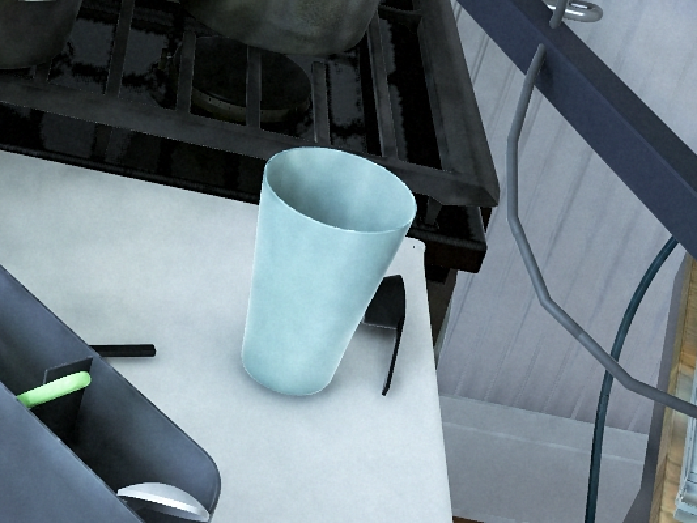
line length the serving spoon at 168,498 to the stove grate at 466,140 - 68.9 cm
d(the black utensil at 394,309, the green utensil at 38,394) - 42.0 cm
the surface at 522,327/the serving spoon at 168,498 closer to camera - The serving spoon at 168,498
